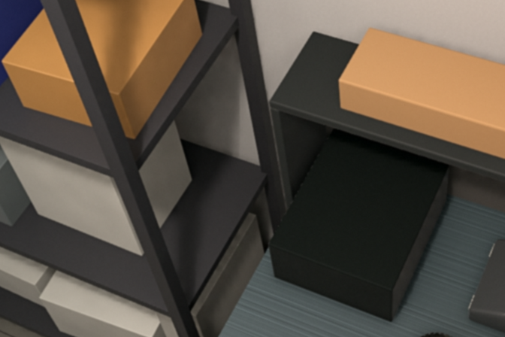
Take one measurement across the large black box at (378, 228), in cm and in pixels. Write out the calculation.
Actual span ≈ 25.8 cm
Edges: (297, 192), (424, 249)
Span in the image = √((424 − 297)² + (249 − 192)²) = 139 px
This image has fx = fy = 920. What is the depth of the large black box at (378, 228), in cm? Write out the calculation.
Distance from the camera = focal length × actual span / span in the image = 920 × 25.8 / 139 = 170.8 cm
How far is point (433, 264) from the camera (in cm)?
174.6
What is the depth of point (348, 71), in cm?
150.2
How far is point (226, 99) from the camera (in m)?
1.986
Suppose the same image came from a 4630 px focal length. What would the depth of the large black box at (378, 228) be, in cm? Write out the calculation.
Distance from the camera = focal length × actual span / span in the image = 4630 × 25.8 / 139 = 859.4 cm
